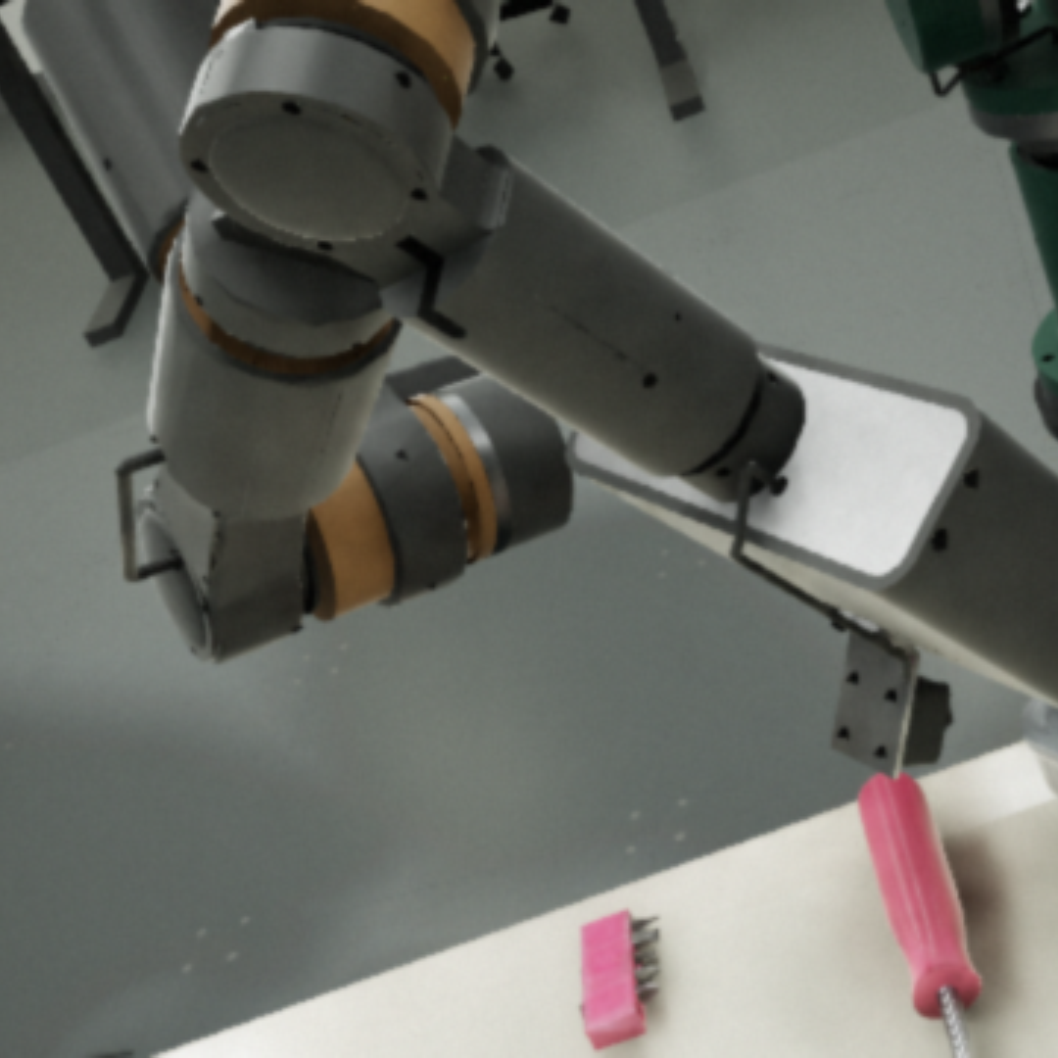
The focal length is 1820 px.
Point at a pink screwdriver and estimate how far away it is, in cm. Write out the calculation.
Pixel: (941, 965)
Edges: (887, 925), (960, 906)
Size in the image = sqrt((960 - 887)**2 + (925 - 906)**2) = 75 px
Real size ~ 2.1 cm
Depth = focal length * real size / size in the image = 1820 * 2.1 / 75 = 51.0 cm
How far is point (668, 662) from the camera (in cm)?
208.0
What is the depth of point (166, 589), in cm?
62.4
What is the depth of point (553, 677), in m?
2.14
